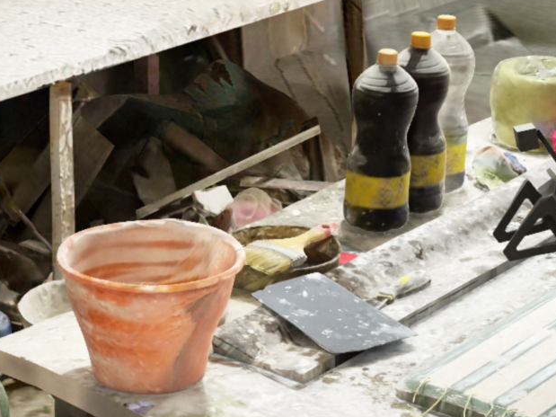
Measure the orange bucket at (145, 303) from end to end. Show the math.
Real size ≈ 19.6 cm
Opposite edges: (73, 312), (228, 302)
Apparent size = √((228 − 73)² + (312 − 302)²) = 155 px
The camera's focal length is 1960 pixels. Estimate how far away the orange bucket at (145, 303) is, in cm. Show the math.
Distance = focal length × real size / apparent size = 1960 × 19.6 / 155 = 247.8 cm
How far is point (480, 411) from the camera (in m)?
2.460
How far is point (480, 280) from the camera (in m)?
2.891
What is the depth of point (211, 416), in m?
2.458
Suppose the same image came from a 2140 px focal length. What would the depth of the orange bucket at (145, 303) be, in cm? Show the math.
Distance = focal length × real size / apparent size = 2140 × 19.6 / 155 = 270.6 cm
